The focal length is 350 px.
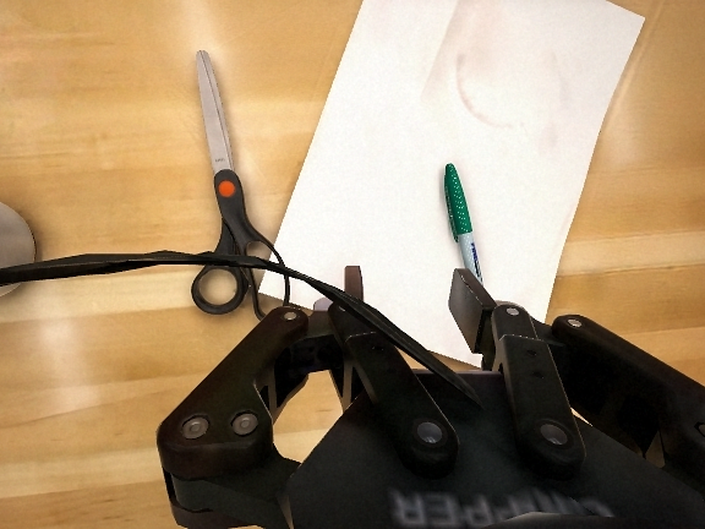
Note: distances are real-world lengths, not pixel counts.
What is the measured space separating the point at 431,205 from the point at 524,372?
0.199 m

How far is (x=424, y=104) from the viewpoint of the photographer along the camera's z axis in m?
0.269

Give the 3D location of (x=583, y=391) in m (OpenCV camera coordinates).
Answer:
(0.078, 0.043, 0.122)

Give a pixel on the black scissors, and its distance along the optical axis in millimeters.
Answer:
(230, 189), 247 millimeters

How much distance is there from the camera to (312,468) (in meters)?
0.070

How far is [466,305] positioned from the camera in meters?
0.146

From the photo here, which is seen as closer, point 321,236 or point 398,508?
point 398,508

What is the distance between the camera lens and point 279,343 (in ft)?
0.339

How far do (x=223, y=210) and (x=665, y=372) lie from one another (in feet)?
0.788

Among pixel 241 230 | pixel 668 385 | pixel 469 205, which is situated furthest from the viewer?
pixel 469 205

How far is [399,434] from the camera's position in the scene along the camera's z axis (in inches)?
2.78

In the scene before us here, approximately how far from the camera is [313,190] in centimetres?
26.1

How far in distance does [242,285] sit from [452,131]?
0.195 meters

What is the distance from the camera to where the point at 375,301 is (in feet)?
0.877

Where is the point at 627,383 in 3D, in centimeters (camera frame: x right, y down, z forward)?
(7.7, 3.3, 10.1)

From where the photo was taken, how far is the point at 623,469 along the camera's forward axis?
7.3 cm

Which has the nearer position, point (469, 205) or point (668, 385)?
point (668, 385)

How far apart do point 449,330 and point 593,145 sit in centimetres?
18.3
